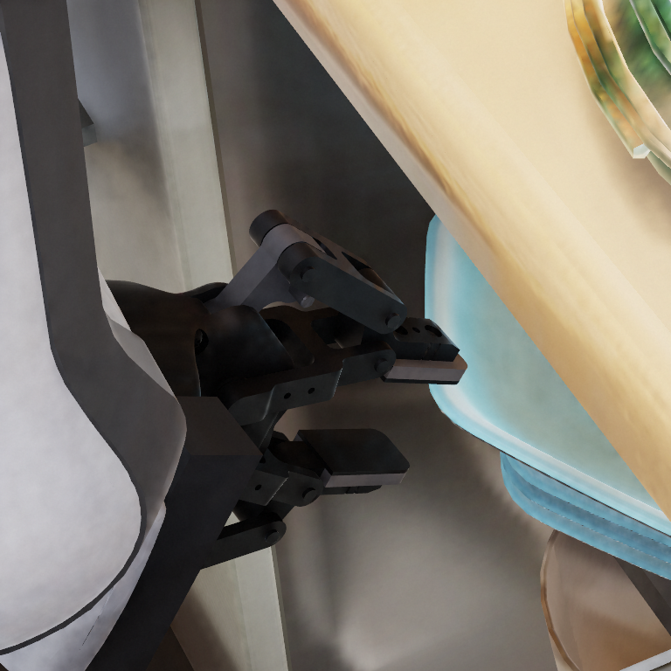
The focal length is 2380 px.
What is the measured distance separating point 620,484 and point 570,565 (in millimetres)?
307

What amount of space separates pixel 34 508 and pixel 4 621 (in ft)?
0.11

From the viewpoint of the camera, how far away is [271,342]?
2.385 feet

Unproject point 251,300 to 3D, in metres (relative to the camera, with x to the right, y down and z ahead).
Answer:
(-0.025, -0.011, 0.717)

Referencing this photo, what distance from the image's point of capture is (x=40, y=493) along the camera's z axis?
495 millimetres

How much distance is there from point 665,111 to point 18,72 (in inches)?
5.78

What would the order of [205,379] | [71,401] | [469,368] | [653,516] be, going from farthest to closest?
[469,368] → [653,516] → [205,379] → [71,401]

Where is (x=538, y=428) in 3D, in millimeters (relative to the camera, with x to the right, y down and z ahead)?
(72, 33, 847)

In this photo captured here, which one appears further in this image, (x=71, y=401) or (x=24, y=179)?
(x=71, y=401)

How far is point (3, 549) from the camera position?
1.637ft

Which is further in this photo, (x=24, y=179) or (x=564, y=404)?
(x=564, y=404)

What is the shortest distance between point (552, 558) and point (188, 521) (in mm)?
481

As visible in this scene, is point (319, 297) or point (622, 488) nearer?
point (319, 297)

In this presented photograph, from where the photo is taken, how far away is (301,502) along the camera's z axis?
2.577ft

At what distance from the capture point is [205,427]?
642mm

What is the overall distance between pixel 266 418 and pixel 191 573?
98 mm

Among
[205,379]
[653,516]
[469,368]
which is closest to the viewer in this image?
[205,379]

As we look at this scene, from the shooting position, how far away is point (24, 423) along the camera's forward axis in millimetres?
483

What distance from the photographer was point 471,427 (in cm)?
80.9

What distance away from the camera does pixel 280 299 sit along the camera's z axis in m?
0.72

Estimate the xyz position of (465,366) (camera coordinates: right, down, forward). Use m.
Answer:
(0.043, 0.010, 0.792)

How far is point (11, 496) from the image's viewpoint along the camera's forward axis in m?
0.49

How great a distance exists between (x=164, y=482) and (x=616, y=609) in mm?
681
